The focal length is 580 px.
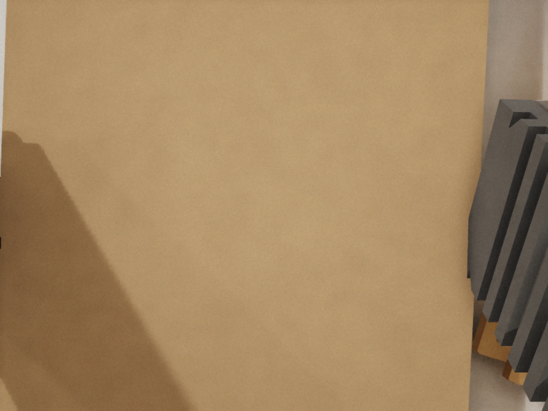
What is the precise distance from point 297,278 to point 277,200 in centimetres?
1.0

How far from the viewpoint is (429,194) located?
76 mm

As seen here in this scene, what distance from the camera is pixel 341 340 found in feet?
0.250

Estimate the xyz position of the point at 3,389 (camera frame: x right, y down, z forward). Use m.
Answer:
(-0.034, 0.023, 0.073)

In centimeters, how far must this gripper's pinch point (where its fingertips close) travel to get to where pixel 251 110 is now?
1.0

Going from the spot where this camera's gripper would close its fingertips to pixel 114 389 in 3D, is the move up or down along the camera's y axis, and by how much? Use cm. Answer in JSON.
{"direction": "down", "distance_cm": 2.6}

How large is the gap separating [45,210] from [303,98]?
0.036 meters

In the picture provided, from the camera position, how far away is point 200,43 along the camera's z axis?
0.074 meters

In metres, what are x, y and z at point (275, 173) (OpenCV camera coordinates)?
(0.000, -0.004, 0.075)

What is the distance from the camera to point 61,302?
0.074 m

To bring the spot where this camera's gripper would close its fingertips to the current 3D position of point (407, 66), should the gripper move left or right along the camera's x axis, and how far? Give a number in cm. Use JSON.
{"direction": "right", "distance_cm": 2.1}

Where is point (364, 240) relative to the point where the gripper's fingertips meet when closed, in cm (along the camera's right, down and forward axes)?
(1.5, 0.7, 0.4)

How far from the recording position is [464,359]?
0.254ft

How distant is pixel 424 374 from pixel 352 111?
36mm

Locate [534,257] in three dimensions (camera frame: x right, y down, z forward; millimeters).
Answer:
(27, 5, 60)

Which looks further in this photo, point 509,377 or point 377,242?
point 509,377

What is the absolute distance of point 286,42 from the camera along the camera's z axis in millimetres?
75

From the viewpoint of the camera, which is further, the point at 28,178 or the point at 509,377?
the point at 509,377

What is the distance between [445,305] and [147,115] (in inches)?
1.82

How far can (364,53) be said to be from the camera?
7.6 cm

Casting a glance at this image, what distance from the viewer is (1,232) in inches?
2.87

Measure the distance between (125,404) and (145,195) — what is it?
2.7cm

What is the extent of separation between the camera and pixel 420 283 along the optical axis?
0.252ft
